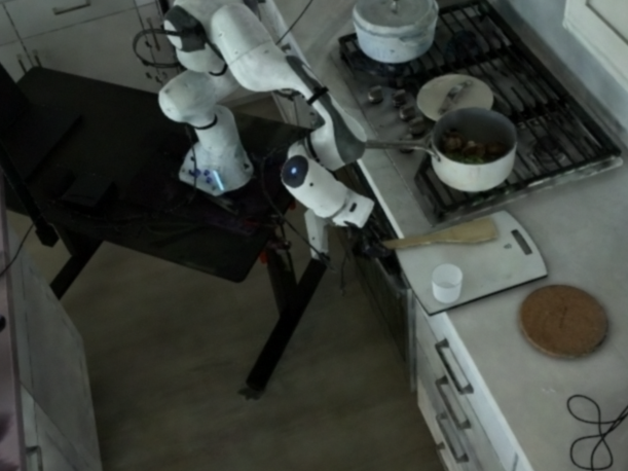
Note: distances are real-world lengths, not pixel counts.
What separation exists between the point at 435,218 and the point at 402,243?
116 mm

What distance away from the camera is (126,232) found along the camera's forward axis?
7.243 ft

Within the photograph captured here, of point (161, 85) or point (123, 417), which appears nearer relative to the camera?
point (123, 417)

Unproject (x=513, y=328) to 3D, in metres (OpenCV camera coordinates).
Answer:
(0.429, 0.200, 1.655)

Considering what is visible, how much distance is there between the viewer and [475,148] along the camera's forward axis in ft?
6.133

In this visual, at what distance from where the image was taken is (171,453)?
2583 mm

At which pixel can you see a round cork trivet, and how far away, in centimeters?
[570, 328], 162.8 centimeters

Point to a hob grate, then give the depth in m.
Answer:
(570, 102), 2.023 m

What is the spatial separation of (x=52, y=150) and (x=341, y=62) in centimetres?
98.1

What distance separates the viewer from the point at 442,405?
2.113 meters

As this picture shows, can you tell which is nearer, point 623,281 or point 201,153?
point 623,281

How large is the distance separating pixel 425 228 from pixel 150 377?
1.365m

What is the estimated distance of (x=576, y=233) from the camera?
1800 millimetres

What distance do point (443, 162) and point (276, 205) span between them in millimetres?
605

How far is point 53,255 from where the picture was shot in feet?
10.569

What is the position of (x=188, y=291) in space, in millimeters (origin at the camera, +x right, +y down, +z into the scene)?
(-490, 219, 3017)

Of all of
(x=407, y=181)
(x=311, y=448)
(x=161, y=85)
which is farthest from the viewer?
(x=161, y=85)

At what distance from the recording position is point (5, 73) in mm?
2579

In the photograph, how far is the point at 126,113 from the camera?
2591mm

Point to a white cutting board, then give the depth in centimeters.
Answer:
(480,270), 175.1 centimeters

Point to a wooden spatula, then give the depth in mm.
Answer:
(475, 231), 1817 mm

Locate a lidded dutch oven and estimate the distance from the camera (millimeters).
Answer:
[420, 40], 2097 millimeters

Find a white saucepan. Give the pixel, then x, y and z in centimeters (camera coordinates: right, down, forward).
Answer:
(497, 123), at (45.0, -27.3, 188.4)
